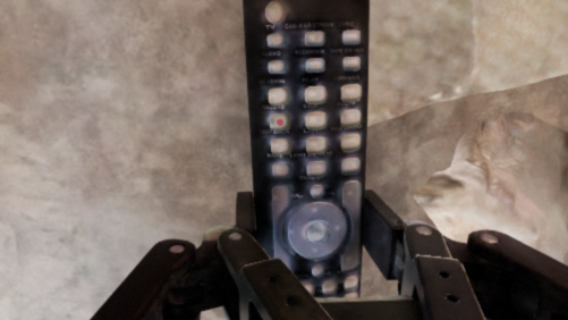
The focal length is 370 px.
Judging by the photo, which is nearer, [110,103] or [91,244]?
[110,103]

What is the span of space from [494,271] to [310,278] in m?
0.068

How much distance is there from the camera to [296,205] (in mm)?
149

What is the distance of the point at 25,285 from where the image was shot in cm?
19.3

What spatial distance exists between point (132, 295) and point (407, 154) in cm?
15.9

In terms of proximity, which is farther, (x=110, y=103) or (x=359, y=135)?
(x=110, y=103)

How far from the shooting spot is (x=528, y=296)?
11.7 centimetres

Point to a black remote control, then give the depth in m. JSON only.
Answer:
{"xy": [316, 207], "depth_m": 0.149}

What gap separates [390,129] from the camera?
198 millimetres

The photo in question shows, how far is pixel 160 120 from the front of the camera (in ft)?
0.579

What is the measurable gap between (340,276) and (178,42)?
0.128 m

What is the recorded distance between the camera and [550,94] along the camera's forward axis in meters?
0.206

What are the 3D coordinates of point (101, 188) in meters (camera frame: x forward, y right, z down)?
(0.183, -0.095, 0.015)

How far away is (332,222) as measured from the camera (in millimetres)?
153

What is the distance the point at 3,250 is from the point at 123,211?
0.224 feet

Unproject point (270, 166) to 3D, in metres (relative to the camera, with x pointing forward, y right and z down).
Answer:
(0.145, -0.006, 0.002)

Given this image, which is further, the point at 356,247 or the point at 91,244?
the point at 91,244

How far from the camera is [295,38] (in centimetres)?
13.3
